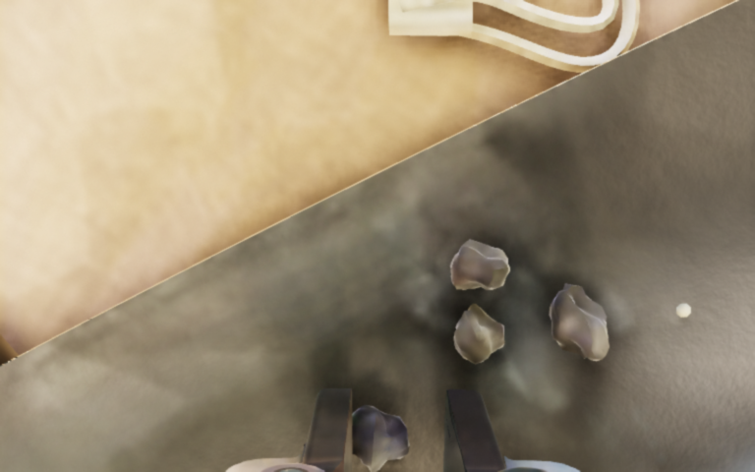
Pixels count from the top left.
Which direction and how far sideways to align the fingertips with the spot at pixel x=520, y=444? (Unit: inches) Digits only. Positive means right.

0.9

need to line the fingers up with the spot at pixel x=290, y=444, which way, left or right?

left

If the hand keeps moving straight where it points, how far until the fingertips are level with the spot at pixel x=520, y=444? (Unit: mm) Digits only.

8

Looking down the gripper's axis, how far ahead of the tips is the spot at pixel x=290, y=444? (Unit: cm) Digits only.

0.9

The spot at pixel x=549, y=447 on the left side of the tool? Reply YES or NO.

NO

